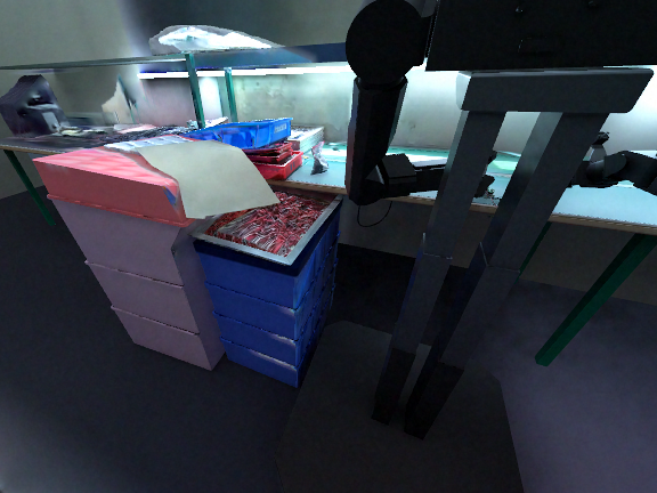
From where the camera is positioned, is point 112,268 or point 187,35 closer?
point 112,268

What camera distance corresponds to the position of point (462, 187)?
0.43 meters

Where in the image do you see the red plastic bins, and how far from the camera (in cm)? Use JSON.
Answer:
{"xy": [288, 167], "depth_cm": 110.9}

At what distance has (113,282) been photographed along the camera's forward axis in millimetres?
943

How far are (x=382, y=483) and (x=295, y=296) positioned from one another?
52.5 cm

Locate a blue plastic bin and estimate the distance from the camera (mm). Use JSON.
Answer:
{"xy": [275, 130], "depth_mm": 1078}

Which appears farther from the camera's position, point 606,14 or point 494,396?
point 494,396

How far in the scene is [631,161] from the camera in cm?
73.4

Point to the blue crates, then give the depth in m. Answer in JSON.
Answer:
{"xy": [246, 306], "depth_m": 0.926}

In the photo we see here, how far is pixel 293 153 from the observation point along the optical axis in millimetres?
1252

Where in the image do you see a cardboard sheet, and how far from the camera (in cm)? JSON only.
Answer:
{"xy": [219, 182], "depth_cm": 79.6}

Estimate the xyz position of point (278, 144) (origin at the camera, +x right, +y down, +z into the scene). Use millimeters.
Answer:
(-260, -490, 1240)

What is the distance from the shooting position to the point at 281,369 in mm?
1085

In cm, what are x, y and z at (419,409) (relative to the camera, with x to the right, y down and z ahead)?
(21.8, 42.1, 73.8)

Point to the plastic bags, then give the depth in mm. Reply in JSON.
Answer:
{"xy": [205, 40], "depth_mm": 1190}

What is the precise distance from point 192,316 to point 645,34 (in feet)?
3.84

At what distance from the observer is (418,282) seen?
0.53 metres

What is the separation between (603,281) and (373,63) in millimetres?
1161

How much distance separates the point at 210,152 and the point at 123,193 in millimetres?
335

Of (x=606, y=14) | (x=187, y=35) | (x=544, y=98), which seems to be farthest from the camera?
(x=187, y=35)

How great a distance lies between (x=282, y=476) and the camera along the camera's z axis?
687 millimetres

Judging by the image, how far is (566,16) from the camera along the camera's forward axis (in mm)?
377
